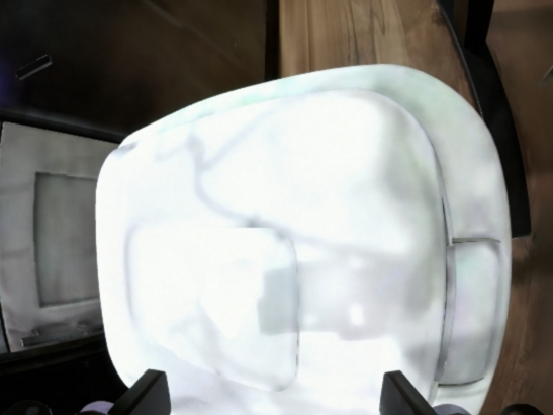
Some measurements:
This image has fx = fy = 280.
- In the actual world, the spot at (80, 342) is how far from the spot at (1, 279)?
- 16 centimeters
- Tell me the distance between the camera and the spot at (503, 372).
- 49 centimeters
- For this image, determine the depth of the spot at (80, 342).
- 33 centimeters
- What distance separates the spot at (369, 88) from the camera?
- 15 centimeters
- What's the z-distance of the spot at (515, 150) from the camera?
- 46 centimeters
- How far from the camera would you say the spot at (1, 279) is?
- 22 centimeters
